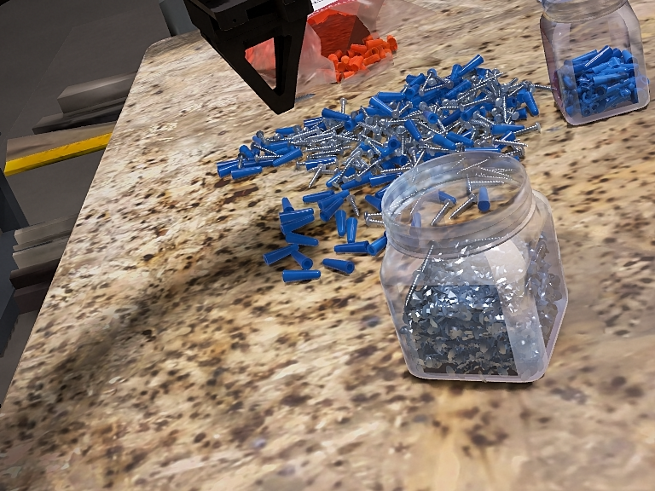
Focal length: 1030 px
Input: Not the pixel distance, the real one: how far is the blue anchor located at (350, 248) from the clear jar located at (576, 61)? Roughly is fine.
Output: roughly 23 cm
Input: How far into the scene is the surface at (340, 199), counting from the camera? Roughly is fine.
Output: roughly 84 cm
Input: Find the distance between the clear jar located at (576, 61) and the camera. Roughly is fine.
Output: roughly 81 cm
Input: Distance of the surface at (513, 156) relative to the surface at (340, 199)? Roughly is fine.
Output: roughly 14 cm
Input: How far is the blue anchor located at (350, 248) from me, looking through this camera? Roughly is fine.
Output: roughly 77 cm
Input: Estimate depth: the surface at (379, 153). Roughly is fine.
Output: roughly 89 cm
